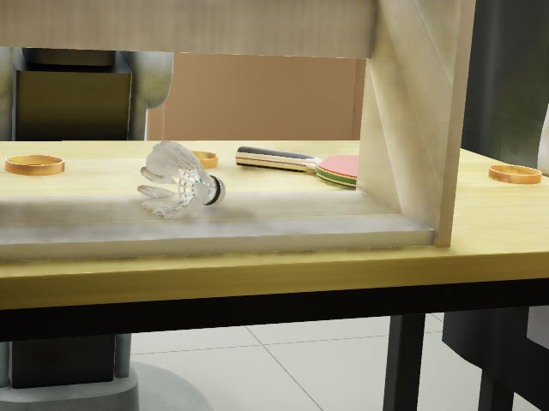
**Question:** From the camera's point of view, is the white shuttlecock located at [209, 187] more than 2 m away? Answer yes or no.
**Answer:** No

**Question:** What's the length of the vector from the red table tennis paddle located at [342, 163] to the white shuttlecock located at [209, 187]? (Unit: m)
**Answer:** 0.313

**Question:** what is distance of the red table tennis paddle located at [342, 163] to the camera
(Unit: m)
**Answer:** 1.130

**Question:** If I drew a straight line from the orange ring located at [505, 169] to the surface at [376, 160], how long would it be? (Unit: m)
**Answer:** 0.331

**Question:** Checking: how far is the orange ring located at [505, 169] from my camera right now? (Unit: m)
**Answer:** 1.217

